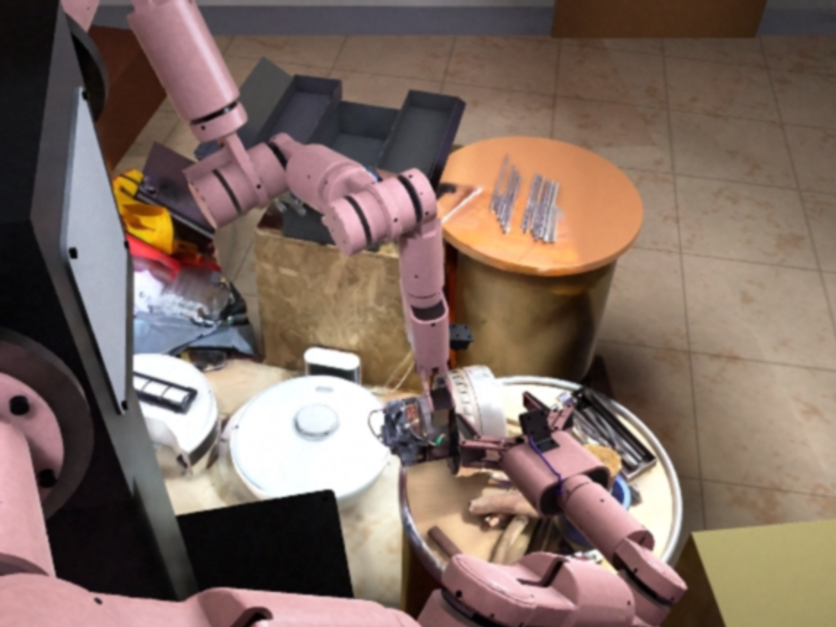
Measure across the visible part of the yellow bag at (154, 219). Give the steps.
True size ≈ 10.2 cm
Endpoints: (134, 235), (167, 209)
Apparent size = sqrt((167 - 134)^2 + (235 - 209)^2) = 42 px
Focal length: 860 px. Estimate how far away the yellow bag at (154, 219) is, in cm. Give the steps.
Depth = focal length * true size / apparent size = 860 * 10.2 / 42 = 208.9 cm
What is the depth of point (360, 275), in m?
1.83
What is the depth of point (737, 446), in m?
2.02
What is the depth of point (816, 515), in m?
1.90
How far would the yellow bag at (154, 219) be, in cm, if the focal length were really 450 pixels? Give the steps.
Depth = focal length * true size / apparent size = 450 * 10.2 / 42 = 109.3 cm
